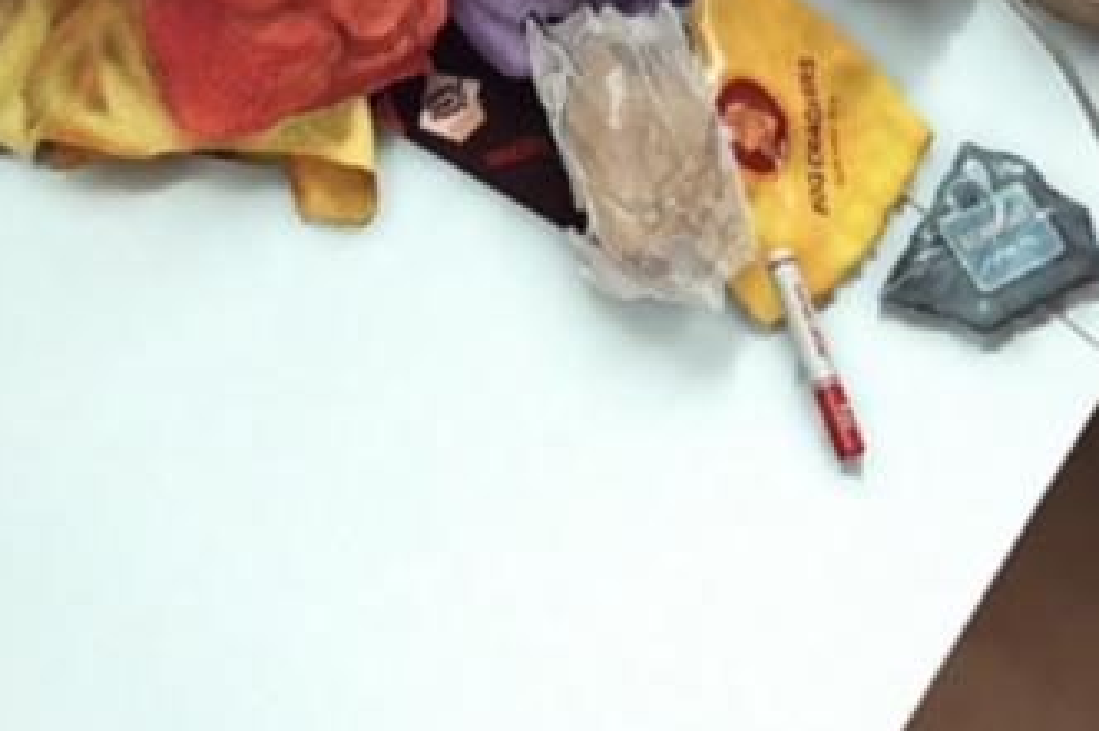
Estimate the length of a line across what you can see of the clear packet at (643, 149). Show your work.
Real size ≈ 14.8 cm
Endpoints: (613, 7), (675, 300)
Apparent size = √((675 − 613)² + (300 − 7)²) = 299 px
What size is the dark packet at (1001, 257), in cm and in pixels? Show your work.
Real size ≈ 8.6 cm
Endpoints: (926, 215), (1065, 293)
Apparent size = √((1065 − 926)² + (293 − 215)²) = 159 px
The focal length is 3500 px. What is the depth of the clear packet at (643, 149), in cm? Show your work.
Depth = focal length × real size ÷ apparent size = 3500 × 14.8 ÷ 299 = 173.2 cm
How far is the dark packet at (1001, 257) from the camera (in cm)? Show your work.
Depth = focal length × real size ÷ apparent size = 3500 × 8.6 ÷ 159 = 189.3 cm
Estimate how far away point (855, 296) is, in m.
1.807
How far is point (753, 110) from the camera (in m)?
1.798
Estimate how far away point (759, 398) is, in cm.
175.2
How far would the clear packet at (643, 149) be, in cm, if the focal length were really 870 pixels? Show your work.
Depth = focal length × real size ÷ apparent size = 870 × 14.8 ÷ 299 = 43.1 cm
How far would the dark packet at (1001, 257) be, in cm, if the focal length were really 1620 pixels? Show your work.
Depth = focal length × real size ÷ apparent size = 1620 × 8.6 ÷ 159 = 87.6 cm
